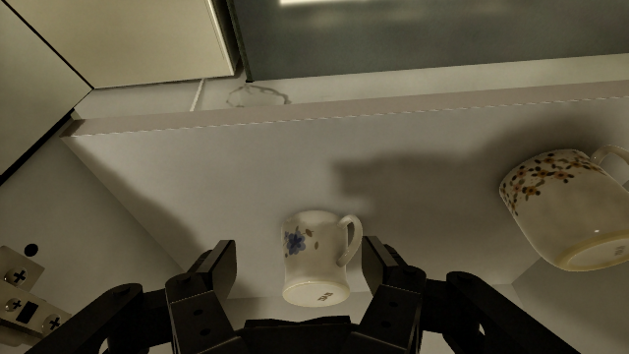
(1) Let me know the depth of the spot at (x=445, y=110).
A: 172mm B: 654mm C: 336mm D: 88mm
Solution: A
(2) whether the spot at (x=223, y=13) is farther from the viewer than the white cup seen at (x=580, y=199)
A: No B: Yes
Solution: B
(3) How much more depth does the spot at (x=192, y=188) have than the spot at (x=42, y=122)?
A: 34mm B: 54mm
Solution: B
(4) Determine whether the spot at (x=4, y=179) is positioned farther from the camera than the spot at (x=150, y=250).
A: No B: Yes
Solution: A
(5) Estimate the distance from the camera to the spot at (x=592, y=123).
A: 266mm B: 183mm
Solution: B
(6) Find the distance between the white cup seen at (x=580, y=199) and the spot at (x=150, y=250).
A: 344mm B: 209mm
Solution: A
